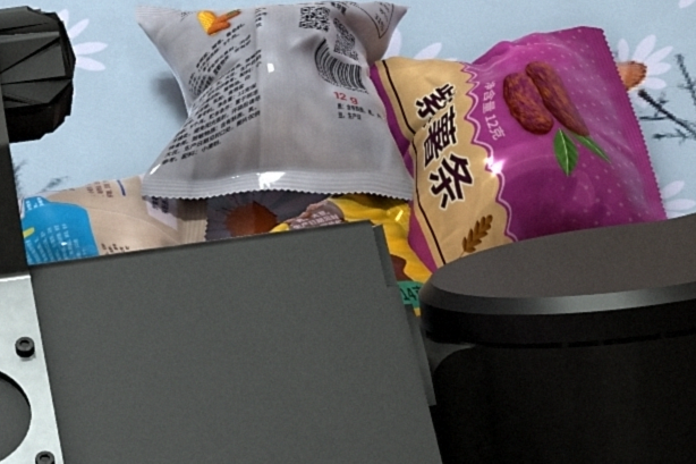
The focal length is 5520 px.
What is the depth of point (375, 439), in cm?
153.6
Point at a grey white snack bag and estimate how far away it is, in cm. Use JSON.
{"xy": [290, 134], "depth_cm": 225.6}
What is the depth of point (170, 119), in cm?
234.3
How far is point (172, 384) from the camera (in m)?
1.55
